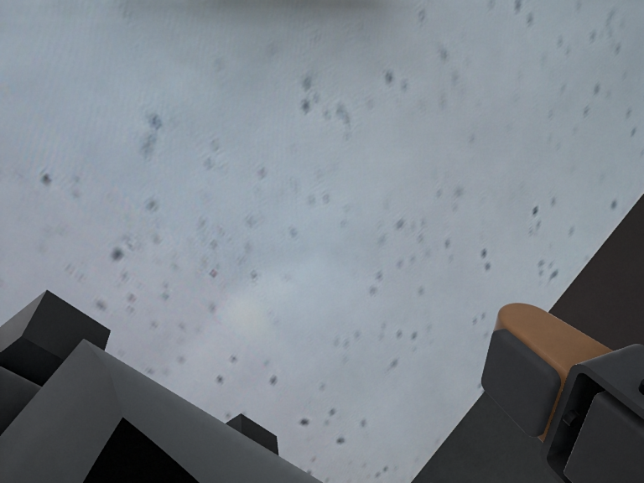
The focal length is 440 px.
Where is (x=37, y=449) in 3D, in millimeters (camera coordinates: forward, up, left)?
(18, -8, 11)

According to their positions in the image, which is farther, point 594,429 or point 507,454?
point 507,454

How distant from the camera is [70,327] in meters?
0.029

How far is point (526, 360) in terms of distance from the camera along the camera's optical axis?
11.0cm

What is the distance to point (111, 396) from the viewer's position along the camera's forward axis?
17mm

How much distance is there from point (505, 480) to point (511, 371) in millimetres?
445

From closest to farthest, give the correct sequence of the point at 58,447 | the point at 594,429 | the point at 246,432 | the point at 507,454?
the point at 58,447 → the point at 246,432 → the point at 594,429 → the point at 507,454

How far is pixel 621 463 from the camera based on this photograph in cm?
9.2

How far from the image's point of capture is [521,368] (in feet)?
0.368

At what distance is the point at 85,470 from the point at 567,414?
0.119 metres

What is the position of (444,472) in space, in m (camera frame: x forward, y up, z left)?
(0.440, -0.233, -0.124)

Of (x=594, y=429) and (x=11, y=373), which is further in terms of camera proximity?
(x=594, y=429)

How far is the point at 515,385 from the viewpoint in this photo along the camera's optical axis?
0.379 feet

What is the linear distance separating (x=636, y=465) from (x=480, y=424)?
0.390 meters

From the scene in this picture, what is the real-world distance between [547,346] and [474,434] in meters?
0.383

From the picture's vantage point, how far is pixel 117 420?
0.61 inches

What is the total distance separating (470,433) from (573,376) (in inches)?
15.16

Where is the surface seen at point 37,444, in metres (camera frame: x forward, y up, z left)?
(0.018, -0.008, 0.012)

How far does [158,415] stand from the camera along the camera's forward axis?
0.018 metres

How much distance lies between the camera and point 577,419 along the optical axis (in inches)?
4.16

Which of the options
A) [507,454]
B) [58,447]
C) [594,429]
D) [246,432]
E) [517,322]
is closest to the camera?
[58,447]

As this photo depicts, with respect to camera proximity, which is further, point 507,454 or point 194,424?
point 507,454
